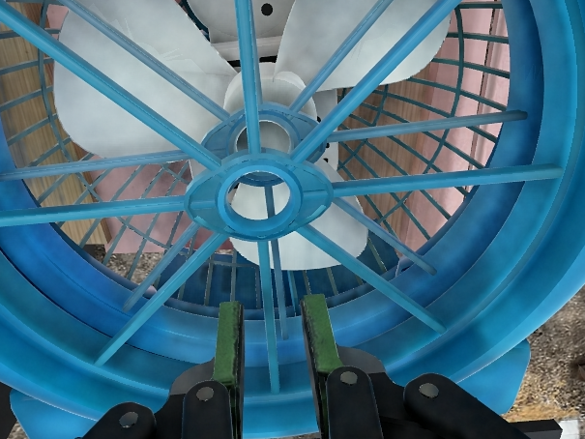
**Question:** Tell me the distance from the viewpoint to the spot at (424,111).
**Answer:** 12 in from the camera.

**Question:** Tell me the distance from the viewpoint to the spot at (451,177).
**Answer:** 6 in from the camera.

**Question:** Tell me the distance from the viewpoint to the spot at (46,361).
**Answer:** 7 in from the camera.

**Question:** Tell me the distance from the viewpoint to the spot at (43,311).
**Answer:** 7 in from the camera.

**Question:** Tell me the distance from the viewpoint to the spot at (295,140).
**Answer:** 7 in from the camera.

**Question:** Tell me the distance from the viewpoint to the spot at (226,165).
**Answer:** 5 in from the camera.

